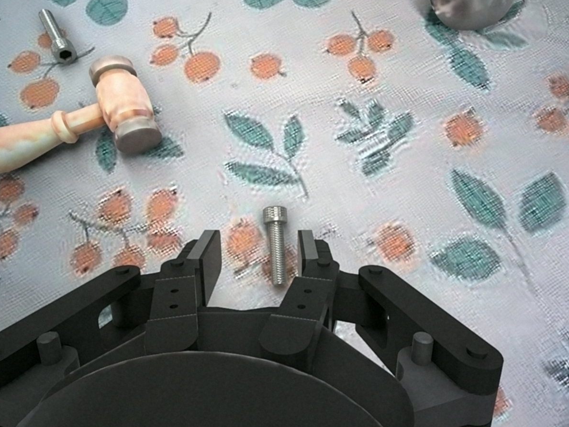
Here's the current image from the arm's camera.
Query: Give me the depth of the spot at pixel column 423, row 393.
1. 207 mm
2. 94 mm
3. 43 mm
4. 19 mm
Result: 2
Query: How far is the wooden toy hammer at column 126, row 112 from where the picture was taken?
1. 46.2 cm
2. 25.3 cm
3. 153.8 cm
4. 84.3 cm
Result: 2
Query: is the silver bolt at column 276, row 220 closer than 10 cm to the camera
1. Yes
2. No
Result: 2
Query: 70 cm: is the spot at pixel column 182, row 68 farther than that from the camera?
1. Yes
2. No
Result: 2
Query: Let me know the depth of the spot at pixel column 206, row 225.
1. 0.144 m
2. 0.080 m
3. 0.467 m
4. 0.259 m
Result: 4
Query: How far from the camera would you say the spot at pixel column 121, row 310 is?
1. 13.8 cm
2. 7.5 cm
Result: 1
